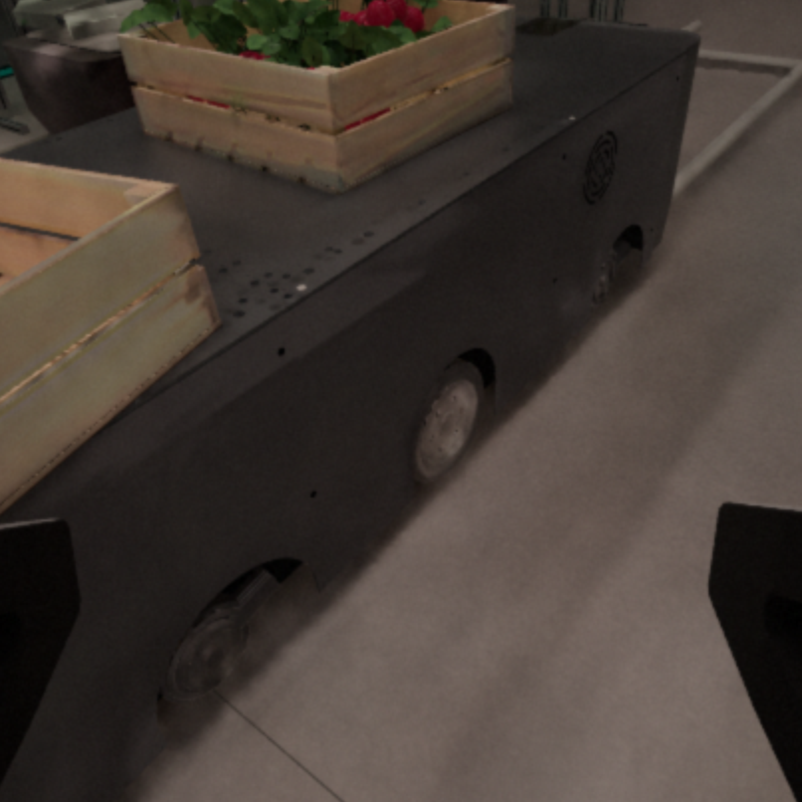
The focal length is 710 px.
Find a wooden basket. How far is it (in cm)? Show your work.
Pixel: (472, 62)
Edge pixels: (139, 117), (512, 86)
Apparent size = sqrt((512 - 139)^2 + (117 - 86)^2) = 374 px
Actual size: about 56.6 cm
Depth = focal length * actual size / apparent size = 710 * 56.6 / 374 = 107.4 cm
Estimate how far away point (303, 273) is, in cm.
73.6
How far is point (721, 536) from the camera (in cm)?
9.5
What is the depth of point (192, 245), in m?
0.604
